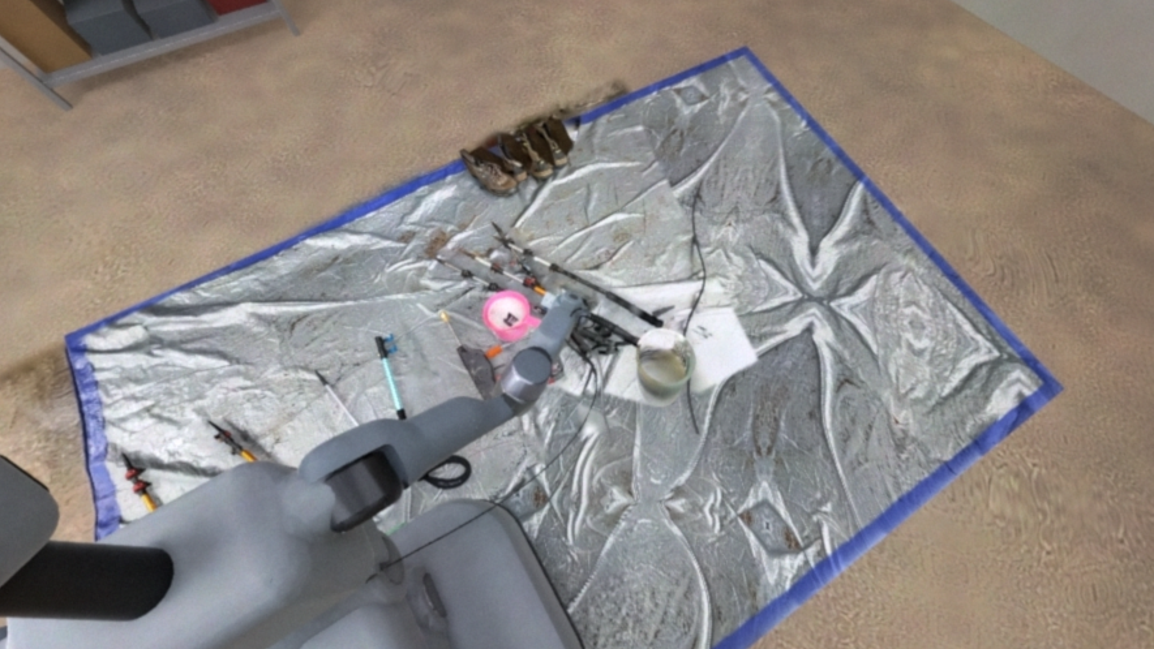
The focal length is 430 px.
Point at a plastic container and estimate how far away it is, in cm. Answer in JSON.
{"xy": [660, 378], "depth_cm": 143.2}
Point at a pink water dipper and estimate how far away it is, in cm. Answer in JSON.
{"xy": [494, 306], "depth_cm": 142.7}
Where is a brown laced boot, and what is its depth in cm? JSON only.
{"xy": [492, 171], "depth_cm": 168.9}
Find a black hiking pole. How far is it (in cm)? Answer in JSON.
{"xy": [650, 318], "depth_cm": 148.9}
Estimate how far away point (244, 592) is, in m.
0.486
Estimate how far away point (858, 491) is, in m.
1.301
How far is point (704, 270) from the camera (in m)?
1.600
